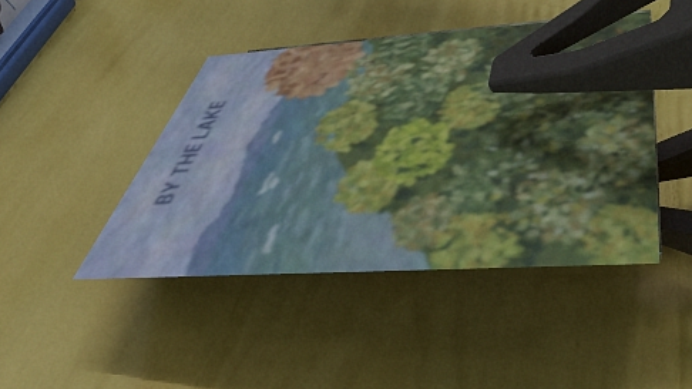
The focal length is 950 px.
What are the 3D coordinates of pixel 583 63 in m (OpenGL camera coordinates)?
(0.066, 0.037, -0.261)

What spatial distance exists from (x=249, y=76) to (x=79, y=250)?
0.09 metres

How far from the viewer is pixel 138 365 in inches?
12.63

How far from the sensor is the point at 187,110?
1.194ft

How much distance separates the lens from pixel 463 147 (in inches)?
11.87

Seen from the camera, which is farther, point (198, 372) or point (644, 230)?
point (198, 372)

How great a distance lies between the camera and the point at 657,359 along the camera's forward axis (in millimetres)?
301

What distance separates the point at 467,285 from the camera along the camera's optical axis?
1.081ft

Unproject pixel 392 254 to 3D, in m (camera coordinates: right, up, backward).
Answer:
(0.013, -0.017, -0.271)

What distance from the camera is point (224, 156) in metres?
0.33

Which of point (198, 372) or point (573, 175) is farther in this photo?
point (198, 372)

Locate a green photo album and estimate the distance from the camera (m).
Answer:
(464, 154), 0.299 m

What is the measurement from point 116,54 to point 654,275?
26.2 centimetres

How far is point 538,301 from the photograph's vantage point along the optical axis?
0.32 meters

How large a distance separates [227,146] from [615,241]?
14.6 centimetres

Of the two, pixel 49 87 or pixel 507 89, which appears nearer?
pixel 507 89

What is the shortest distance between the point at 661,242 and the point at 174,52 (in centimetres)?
24.6

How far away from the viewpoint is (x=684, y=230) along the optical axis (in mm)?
294
